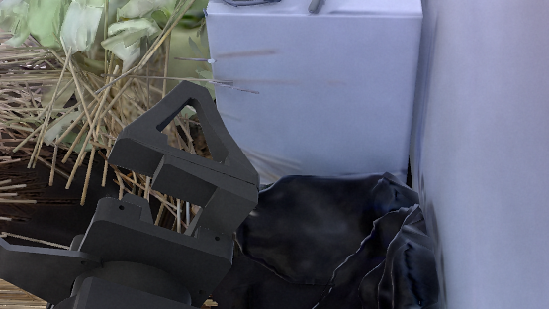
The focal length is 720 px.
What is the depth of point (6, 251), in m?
0.325
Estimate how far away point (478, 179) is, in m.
0.441
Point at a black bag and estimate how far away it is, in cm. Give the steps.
Pixel: (297, 217)
Edge pixels: (263, 265), (368, 173)
Span in the image = sqrt((368 - 263)^2 + (265 - 173)^2) = 140 px
Actual span: about 13.8 cm
Depth = focal length * actual span / span in the image = 720 * 13.8 / 140 = 71.0 cm
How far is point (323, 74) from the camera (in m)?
0.662
